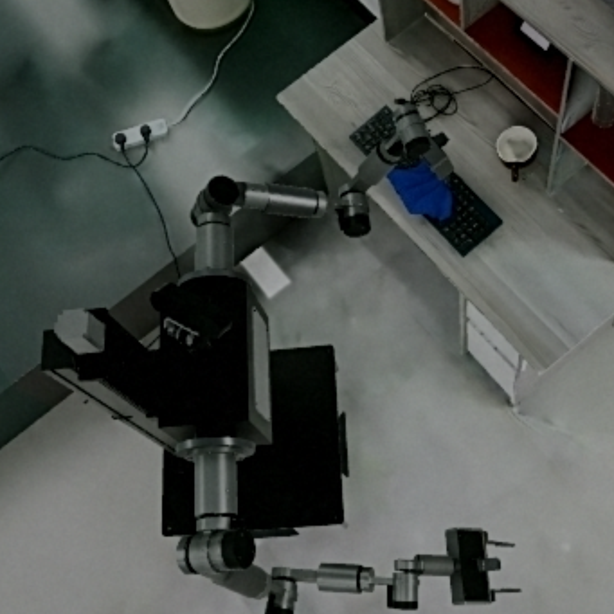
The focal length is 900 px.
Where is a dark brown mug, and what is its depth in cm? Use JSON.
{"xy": [521, 141], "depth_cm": 225.2}
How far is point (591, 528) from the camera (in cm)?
258.1
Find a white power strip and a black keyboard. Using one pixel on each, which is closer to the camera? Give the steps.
White power strip: at (119, 137), depth ≈ 291.5 cm
Black keyboard: at (463, 236), depth ≈ 217.1 cm
Compare the depths: 217.1 < 291.5
Closer: black keyboard
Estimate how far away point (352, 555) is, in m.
2.65
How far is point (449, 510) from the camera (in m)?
2.66
